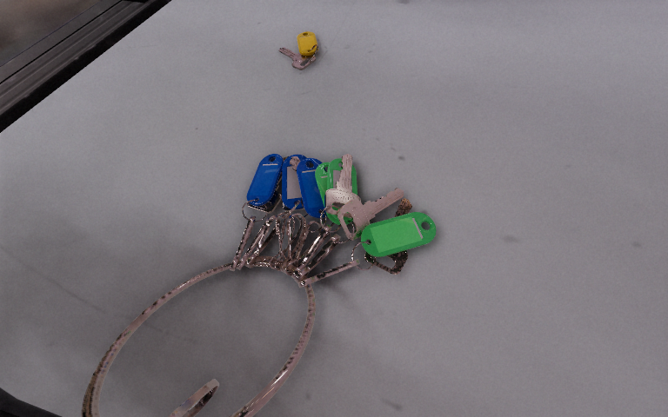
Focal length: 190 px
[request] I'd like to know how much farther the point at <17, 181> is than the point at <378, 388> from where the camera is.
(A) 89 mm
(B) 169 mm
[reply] (A)
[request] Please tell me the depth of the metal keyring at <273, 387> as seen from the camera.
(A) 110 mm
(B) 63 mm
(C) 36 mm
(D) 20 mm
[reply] (B)
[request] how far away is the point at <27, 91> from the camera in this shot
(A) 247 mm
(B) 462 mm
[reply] (A)
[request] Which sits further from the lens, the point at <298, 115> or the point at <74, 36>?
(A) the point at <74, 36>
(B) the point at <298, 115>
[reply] (A)
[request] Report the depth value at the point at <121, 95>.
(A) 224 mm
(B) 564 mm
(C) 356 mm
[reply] (A)
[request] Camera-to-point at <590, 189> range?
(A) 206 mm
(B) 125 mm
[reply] (B)
